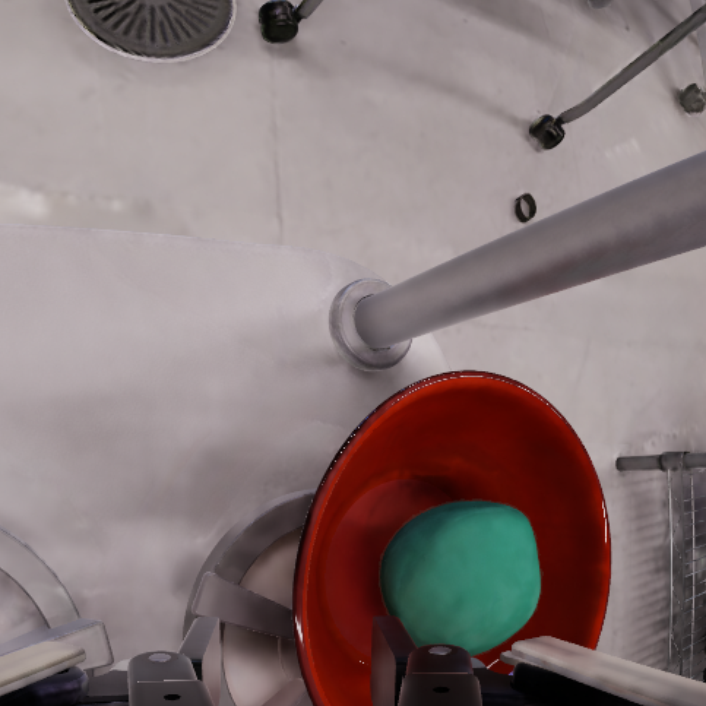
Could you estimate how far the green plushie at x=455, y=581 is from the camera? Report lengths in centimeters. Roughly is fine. 23 cm
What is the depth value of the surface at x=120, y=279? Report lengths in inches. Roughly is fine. 10 in
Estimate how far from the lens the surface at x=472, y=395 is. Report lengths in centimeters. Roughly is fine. 26 cm
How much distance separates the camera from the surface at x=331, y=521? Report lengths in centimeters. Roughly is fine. 26 cm
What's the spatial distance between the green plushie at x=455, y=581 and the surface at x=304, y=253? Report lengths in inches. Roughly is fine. 6 in
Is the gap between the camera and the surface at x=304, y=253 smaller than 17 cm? No
